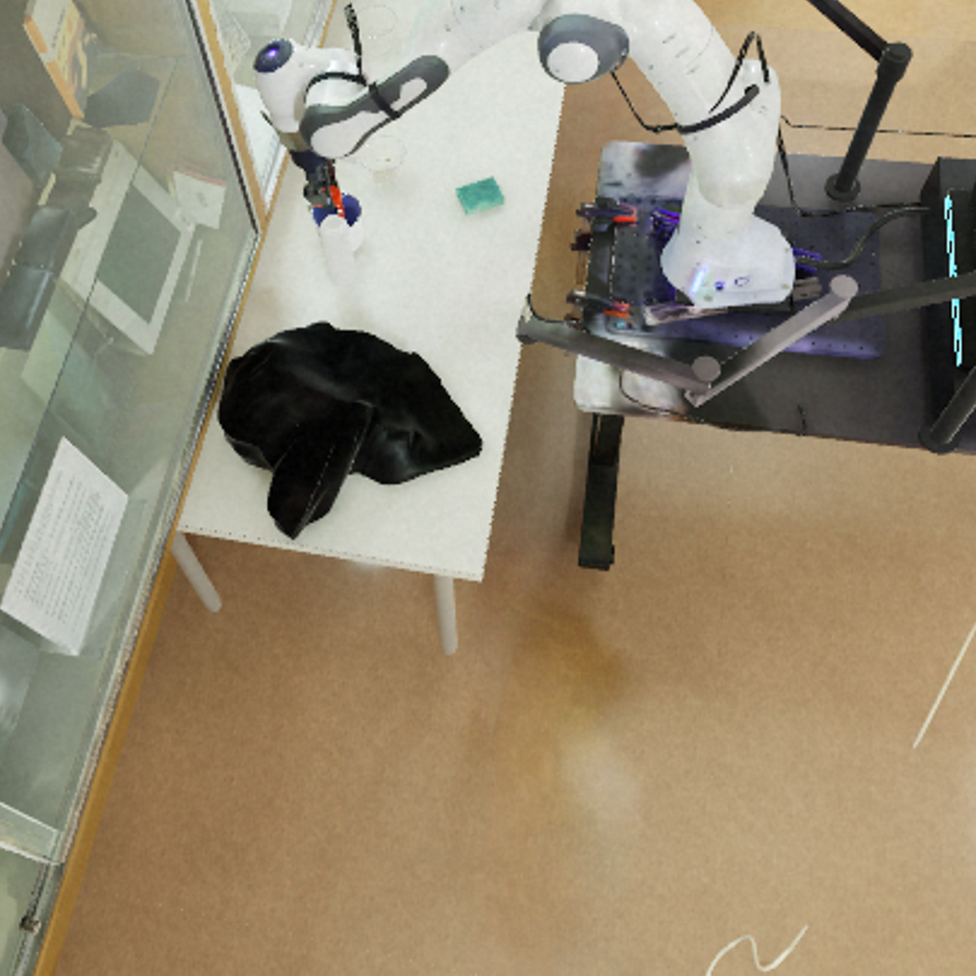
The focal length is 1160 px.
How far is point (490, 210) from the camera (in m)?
2.300
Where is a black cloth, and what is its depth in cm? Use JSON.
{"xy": [295, 422], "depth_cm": 196.1}
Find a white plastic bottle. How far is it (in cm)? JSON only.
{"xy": [343, 275], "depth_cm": 221.8}
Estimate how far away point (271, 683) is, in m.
2.675
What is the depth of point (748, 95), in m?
1.662
